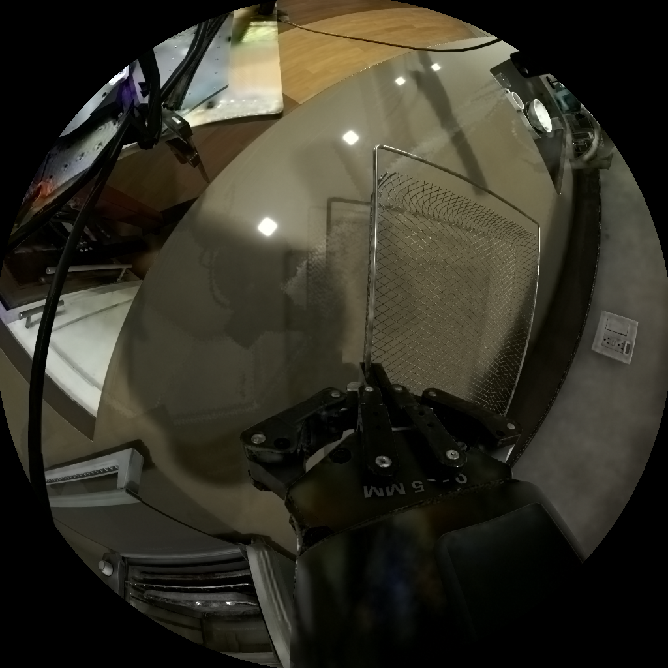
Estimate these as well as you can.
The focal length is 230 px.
Looking at this photo, what's the depth of the surface at (224,441)? I need it in meters. Digits only. 0.220
Looking at this photo, what's the depth of the frying basket located at (373,227)? I need it in meters. Digits only. 0.123
Looking at this photo, what's the depth of the surface at (322,156)? I need it in meters. Digits only. 0.176
Looking at this photo, what's the depth of the surface at (488,433)? I need it in meters. Digits only. 0.082
Looking at this photo, what's the depth of the surface at (237,443)? I need it in meters. Digits only. 0.226
Looking at this photo, what's the depth of the surface at (287,201)? I need it in meters. Digits only. 0.180
